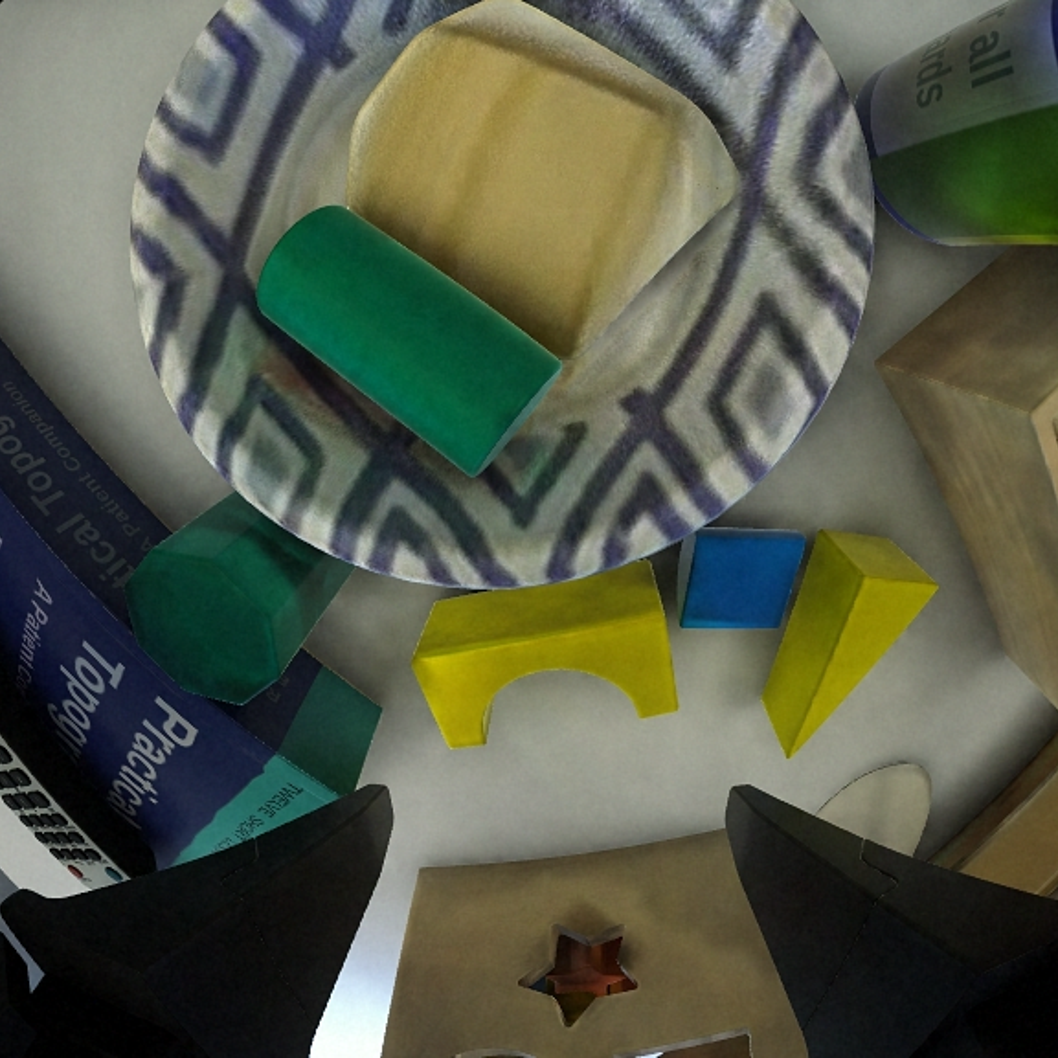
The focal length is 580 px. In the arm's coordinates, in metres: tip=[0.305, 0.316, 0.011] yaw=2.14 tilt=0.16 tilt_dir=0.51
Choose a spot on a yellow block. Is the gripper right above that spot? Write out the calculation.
Yellow block: at (502, 627)
Spot straight below the gripper: (561, 644)
Offset right in the image ~ -0.015 m
Offset up in the image ~ 0.020 m
Image right, in the arm's axes = (cos(yaw), sin(yaw)) = (cos(2.14), sin(2.14)) = (-0.539, 0.842)
Image up, in the arm's axes = (-sin(yaw), cos(yaw)) = (-0.842, -0.539)
Move = offset right * image right + offset up * image up = -0.015 * (-0.539, 0.842) + 0.020 * (-0.842, -0.539) = (-0.009, -0.023) m
Target = tip + move = (0.305, 0.316) + (-0.009, -0.023) = (0.296, 0.293) m
Length of the move = sqrt((-0.009)**2 + (-0.023)**2) = 0.025 m
Lined up (within 0.02 m)? 0.025 >= 0.02, so no
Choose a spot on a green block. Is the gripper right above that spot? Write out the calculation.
Green block: at (357, 302)
Spot straight below the gripper: (561, 644)
Offset right in the image ~ -0.037 m
Offset up in the image ~ 0.096 m
Image right, in the arm's axes = (cos(yaw), sin(yaw)) = (cos(2.14), sin(2.14)) = (-0.539, 0.842)
Image up, in the arm's axes = (-sin(yaw), cos(yaw)) = (-0.842, -0.539)
Move = offset right * image right + offset up * image up = -0.037 * (-0.539, 0.842) + 0.096 * (-0.842, -0.539) = (-0.061, -0.083) m
Target = tip + move = (0.305, 0.316) + (-0.061, -0.083) = (0.244, 0.233) m
Length of the move = sqrt((-0.061)**2 + (-0.083)**2) = 0.103 m
Lined up (within 0.02 m)? 0.103 >= 0.02, so no
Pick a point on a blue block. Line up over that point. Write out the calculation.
Blue block: at (755, 594)
Spot straight below the gripper: (561, 644)
Offset right in the image ~ 0.050 m
Offset up in the image ~ 0.024 m
Image right, in the arm's axes = (cos(yaw), sin(yaw)) = (cos(2.14), sin(2.14)) = (-0.539, 0.842)
Image up, in the arm's axes = (-sin(yaw), cos(yaw)) = (-0.842, -0.539)
Move = offset right * image right + offset up * image up = 0.050 * (-0.539, 0.842) + 0.024 * (-0.842, -0.539) = (-0.047, 0.029) m
Target = tip + move = (0.305, 0.316) + (-0.047, 0.029) = (0.258, 0.345) m
Length of the move = sqrt((-0.047)**2 + 0.029**2) = 0.055 m
Already lined up (within 0.02 m)? 0.055 >= 0.02, so no
